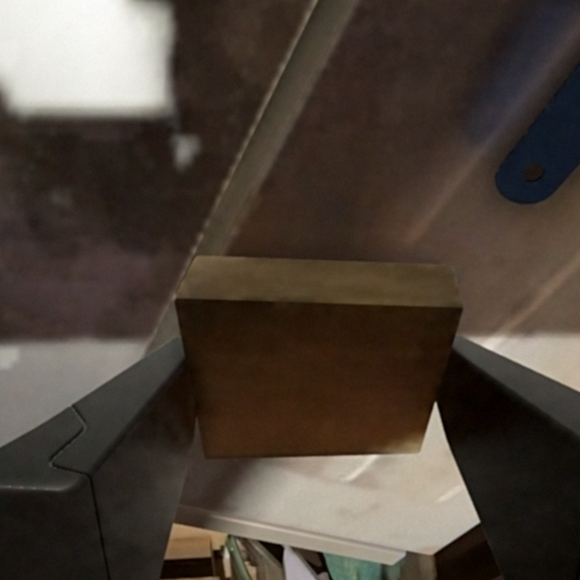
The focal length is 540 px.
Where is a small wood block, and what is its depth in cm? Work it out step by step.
Position in the image: (239, 317)
Endpoints: (185, 358), (448, 358)
Span in pixels = 448 − 185 = 263 px
Physical span ≈ 4.6 cm
Depth = focal length × physical span ÷ span in pixels = 540 × 4.6 ÷ 263 = 9.4 cm
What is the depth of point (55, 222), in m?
0.120
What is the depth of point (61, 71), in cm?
9.9
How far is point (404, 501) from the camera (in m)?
0.210
